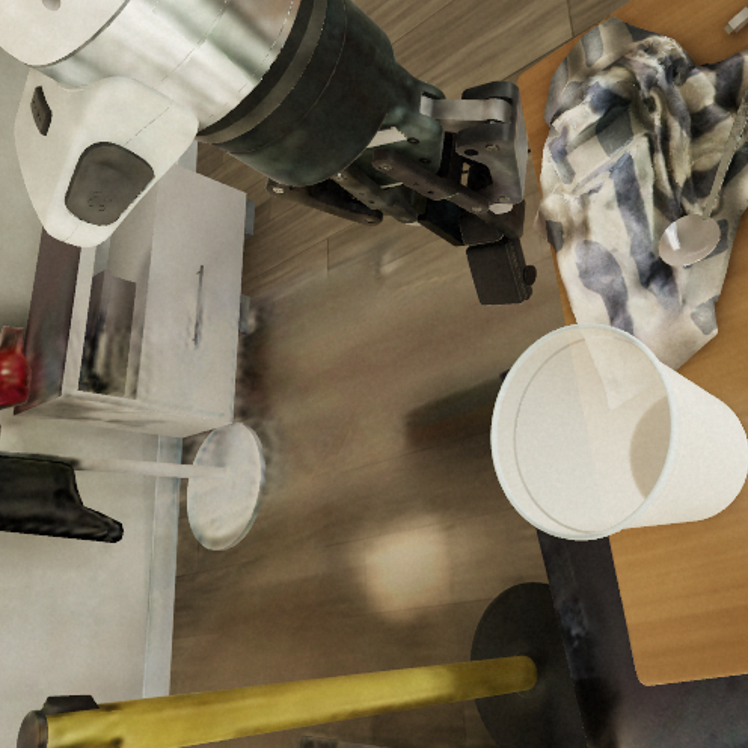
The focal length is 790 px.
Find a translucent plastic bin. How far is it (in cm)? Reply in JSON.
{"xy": [617, 450], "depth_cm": 54.1}
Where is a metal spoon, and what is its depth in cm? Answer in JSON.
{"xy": [680, 237], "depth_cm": 54.1}
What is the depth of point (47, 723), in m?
0.91
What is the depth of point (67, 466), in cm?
205.1
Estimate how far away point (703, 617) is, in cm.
49.0
